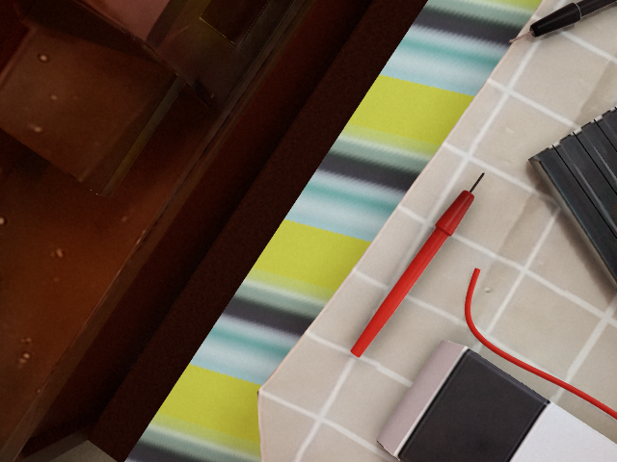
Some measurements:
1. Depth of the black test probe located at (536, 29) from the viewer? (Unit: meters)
0.33 metres
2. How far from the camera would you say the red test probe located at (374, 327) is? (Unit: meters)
0.33 metres
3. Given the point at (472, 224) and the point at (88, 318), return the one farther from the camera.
the point at (88, 318)
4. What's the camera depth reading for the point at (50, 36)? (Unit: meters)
0.44 metres
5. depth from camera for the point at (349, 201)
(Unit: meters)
0.56 metres
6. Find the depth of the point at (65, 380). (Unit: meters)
0.56 metres
